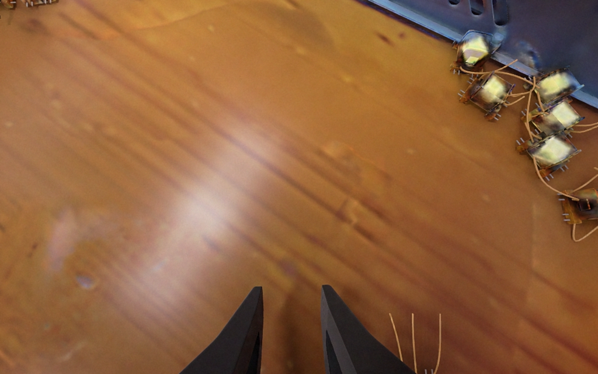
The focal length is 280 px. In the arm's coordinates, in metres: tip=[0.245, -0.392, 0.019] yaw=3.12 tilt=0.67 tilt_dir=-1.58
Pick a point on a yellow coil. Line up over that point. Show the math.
Yellow coil: pixel (546, 154)
Going straight down, the gripper lands at: (292, 291)
Error right in the picture ≈ 0.127 m
Error up in the picture ≈ 0.063 m
Picture right, in the arm's axes = (cos(yaw), sin(yaw)) = (cos(3.12), sin(3.12)) = (-1.000, 0.022)
Picture up, in the arm's axes = (-sin(yaw), cos(yaw)) = (-0.022, -1.000)
Move = error right · picture right + error up · picture up = 0.127 · (-1.000, 0.022) + 0.063 · (-0.022, -1.000) = (-0.128, -0.060) m
Target = tip + move = (0.245, -0.392) + (-0.128, -0.060) = (0.117, -0.452) m
Length of the move = √((-0.128)² + (-0.060)²) = 0.141 m
Lined up before the move (within 0.02 m)? 0.141 ≥ 0.02, so no
